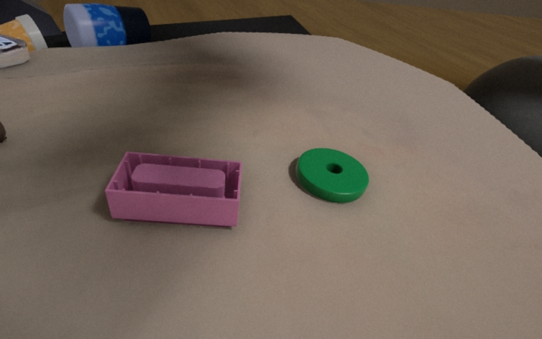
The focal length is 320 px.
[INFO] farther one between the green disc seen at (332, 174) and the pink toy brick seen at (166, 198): The green disc.
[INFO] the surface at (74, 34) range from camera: 487 millimeters.
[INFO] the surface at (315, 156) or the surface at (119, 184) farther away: The surface at (315, 156).
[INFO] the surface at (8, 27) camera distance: 460 millimeters.
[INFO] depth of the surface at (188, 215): 164 millimeters.
